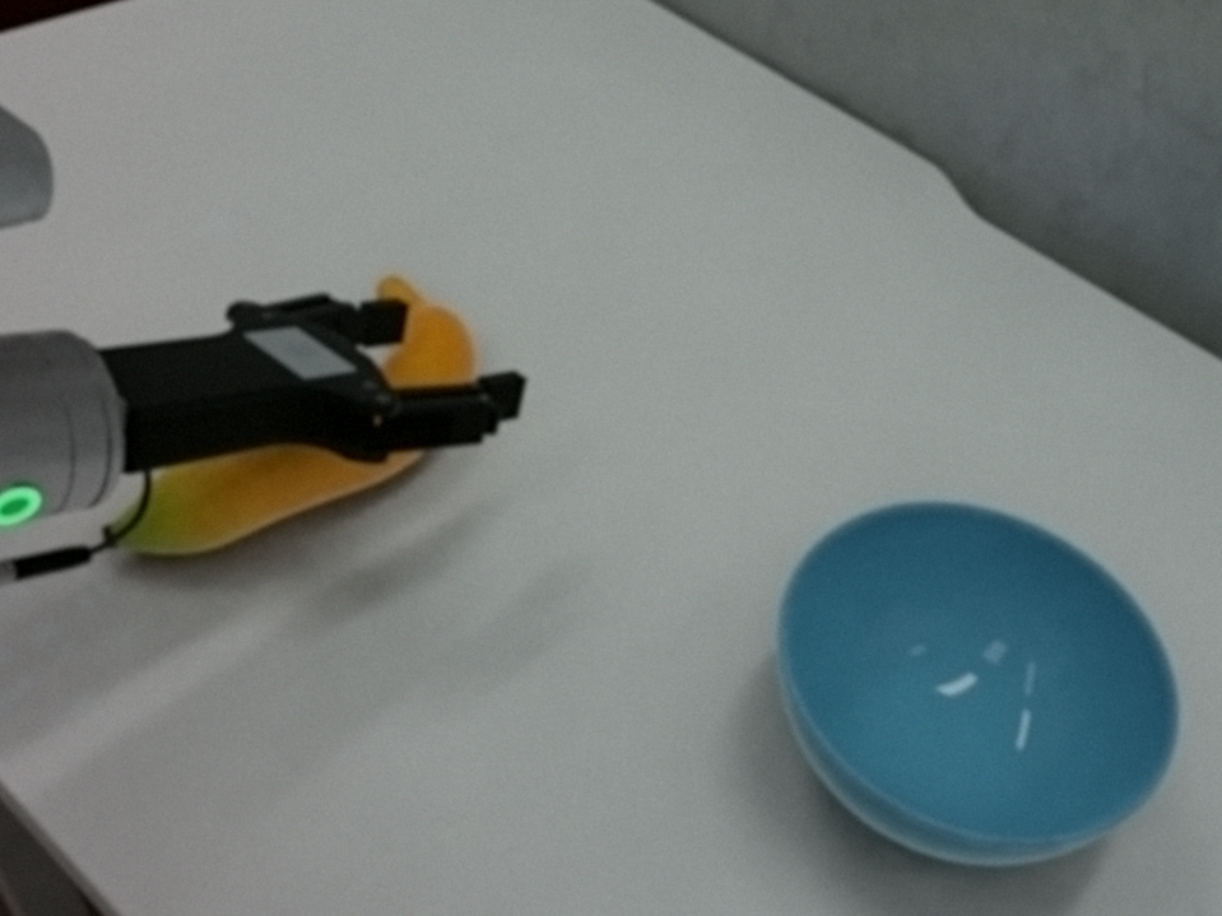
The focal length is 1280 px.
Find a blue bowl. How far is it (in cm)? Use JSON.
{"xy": [944, 678], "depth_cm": 51.8}
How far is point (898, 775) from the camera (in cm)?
48.4
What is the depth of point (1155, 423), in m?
0.668
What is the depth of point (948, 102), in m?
0.794
